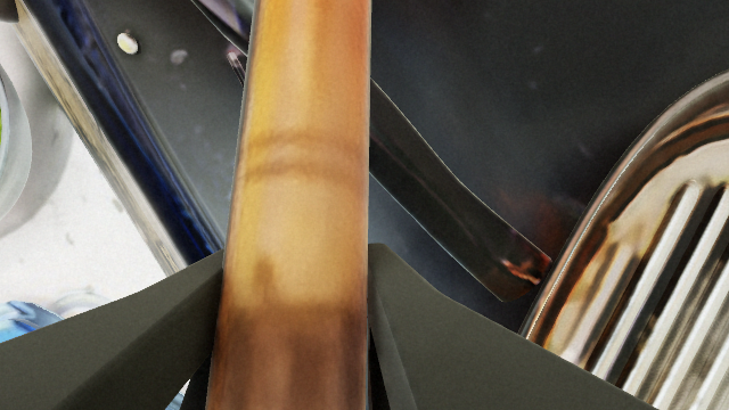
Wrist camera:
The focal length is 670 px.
farther from lens, the wooden handled utensil at (318, 275) or the spot at pixel (522, 181) ... spot at pixel (522, 181)
lens-to-spot at pixel (330, 181) distance (cm) ... 9.0
camera range to the spot at pixel (271, 219) (cm) ... 8.7
